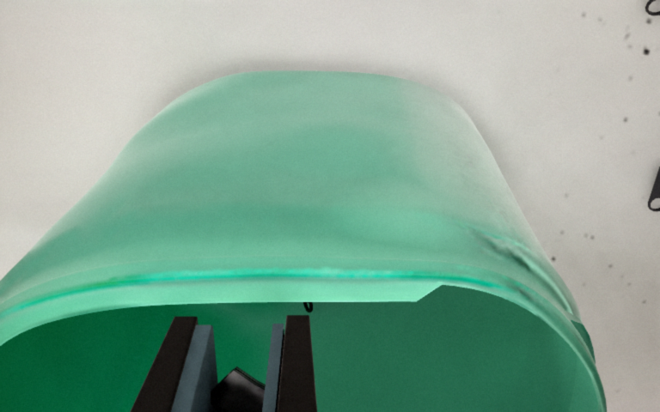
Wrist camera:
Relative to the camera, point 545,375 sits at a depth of 9.8 inches.
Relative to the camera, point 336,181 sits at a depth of 8.4 inches.
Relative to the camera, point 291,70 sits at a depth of 13.0 inches.
